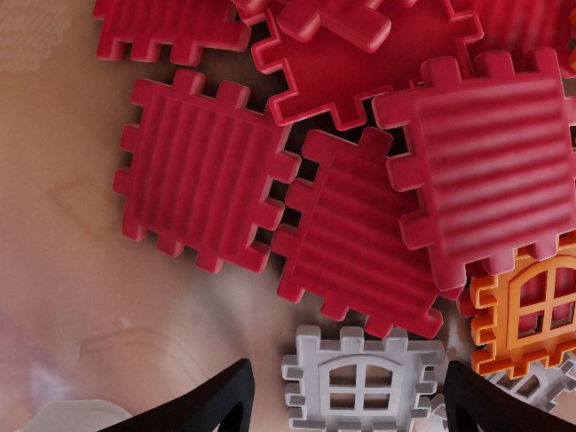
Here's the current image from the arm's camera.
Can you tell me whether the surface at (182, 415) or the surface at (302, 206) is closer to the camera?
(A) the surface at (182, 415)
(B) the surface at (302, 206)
A
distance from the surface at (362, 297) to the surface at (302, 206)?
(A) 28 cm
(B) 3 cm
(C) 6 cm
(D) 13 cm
B
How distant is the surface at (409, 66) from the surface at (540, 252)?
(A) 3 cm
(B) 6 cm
B
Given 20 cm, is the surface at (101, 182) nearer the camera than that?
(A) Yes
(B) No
A
